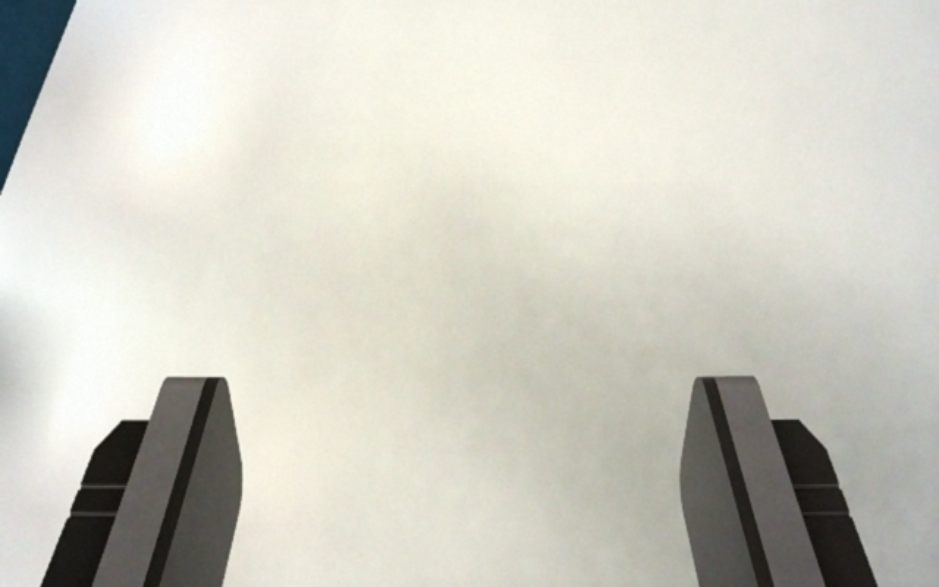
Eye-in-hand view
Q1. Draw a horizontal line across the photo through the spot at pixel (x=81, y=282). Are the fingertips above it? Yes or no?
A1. No

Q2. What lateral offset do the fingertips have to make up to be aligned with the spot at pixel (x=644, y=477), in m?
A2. right by 0.058

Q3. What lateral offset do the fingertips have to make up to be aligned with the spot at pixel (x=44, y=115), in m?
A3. left by 0.148

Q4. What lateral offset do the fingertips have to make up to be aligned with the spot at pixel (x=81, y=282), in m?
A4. left by 0.133

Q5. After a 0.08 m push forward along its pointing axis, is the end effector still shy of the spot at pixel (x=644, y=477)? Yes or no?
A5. Yes

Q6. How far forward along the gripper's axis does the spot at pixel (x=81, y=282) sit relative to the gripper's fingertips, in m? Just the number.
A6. 0.208

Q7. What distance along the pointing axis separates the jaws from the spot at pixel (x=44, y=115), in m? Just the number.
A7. 0.249

